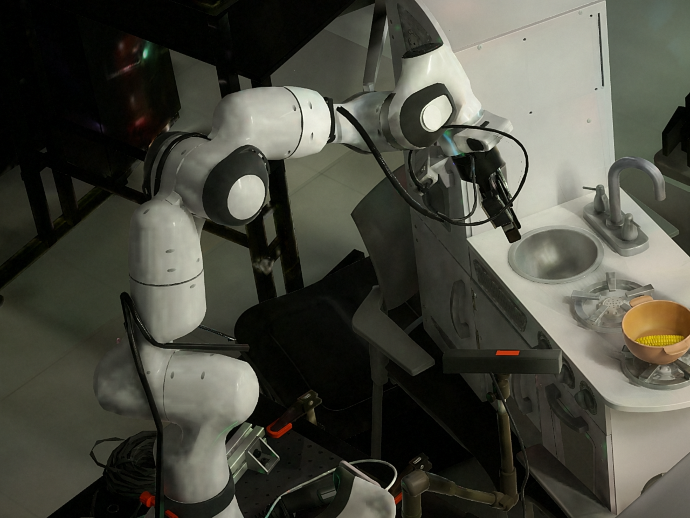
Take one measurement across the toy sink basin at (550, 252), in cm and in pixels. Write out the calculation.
Actual size ~ 16.6 cm
Edges: (507, 254), (604, 254)
Size in pixels = 604 - 507 = 97 px
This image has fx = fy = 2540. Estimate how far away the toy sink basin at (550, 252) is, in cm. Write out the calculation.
Depth = focal length * actual size / size in pixels = 2540 * 16.6 / 97 = 434.7 cm
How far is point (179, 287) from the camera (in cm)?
372.0
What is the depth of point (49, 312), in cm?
583.0
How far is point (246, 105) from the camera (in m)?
3.732
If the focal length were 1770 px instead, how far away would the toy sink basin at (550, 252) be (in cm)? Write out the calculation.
Depth = focal length * actual size / size in pixels = 1770 * 16.6 / 97 = 302.9 cm
